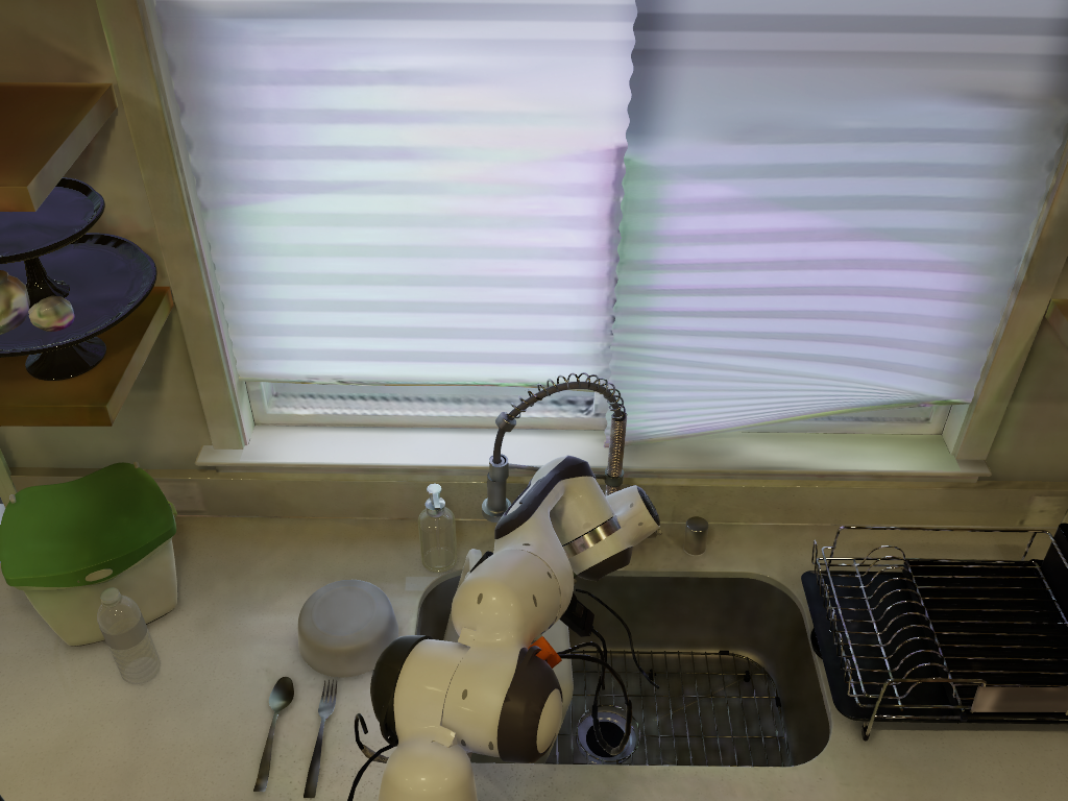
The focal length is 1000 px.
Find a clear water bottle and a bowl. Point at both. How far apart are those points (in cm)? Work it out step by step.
Clear water bottle: at (132, 660), depth ≈ 163.5 cm
Bowl: at (363, 622), depth ≈ 169.7 cm
Difference in the image plane ≈ 37.0 cm
Depth difference = 169.7 − 163.5 = 6.2 cm
Distance = √(difference in the image plane² + depth difference²) = √(37.0² + 6.2²) = 37.5 cm
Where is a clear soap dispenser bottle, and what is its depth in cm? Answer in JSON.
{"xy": [444, 556], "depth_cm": 184.4}
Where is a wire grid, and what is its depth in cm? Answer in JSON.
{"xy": [651, 675], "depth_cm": 195.7}
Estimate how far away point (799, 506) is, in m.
1.946
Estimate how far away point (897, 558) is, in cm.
178.8
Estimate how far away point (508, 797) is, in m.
1.528
